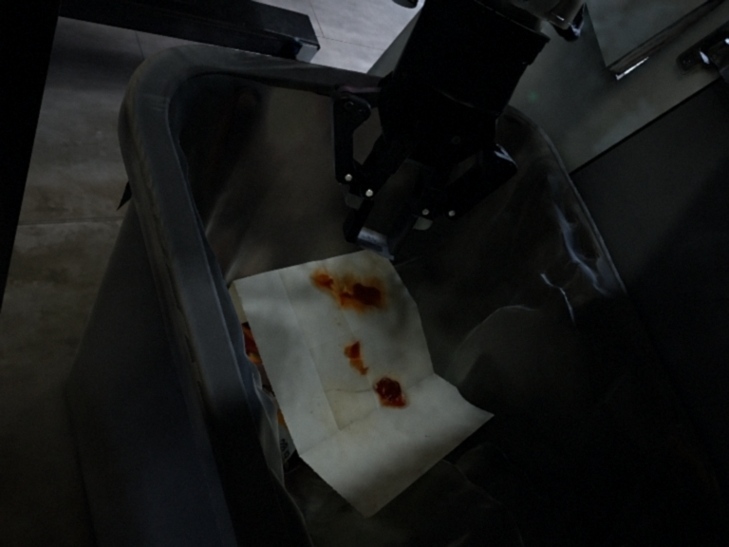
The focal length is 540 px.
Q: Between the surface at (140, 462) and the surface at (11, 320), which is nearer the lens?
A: surface at (140, 462)
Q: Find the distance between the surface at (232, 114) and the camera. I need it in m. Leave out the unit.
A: 0.334
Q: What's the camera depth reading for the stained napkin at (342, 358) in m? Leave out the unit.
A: 0.453
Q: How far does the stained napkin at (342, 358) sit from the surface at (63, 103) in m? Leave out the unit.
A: 0.695
